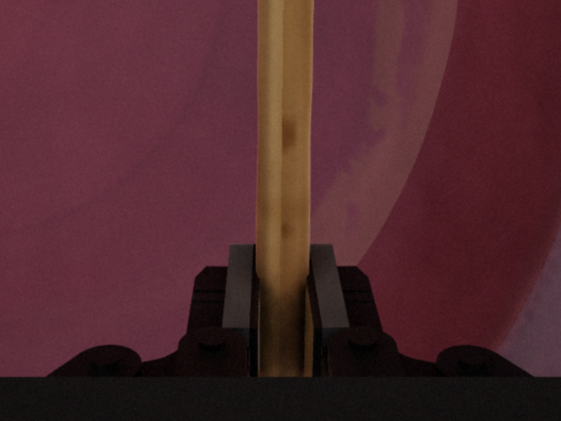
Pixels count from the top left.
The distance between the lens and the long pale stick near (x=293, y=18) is 6.9 inches.
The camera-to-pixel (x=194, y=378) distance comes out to 2.0 inches.
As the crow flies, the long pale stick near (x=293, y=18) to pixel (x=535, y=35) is 5.1 inches.
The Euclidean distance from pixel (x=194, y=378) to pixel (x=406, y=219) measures 11.8 inches.
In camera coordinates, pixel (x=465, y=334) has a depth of 12.0 inches.
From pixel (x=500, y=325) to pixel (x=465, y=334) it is 0.6 inches.
